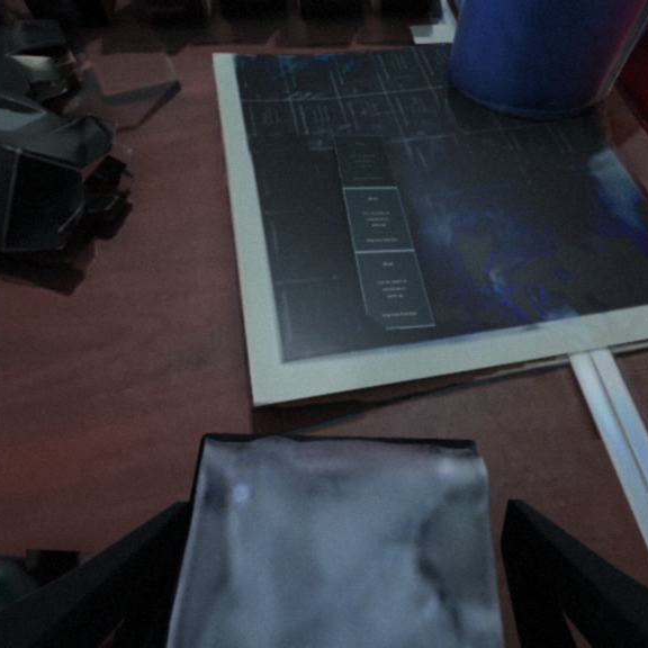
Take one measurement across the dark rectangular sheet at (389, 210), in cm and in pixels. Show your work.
True size ≈ 21.7 cm
Edges: (233, 229), (641, 181)
Apparent size = √((641 − 233)² + (229 − 181)²) = 411 px
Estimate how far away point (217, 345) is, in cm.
19.7
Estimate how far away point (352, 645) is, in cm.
6.0
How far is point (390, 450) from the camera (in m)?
0.074
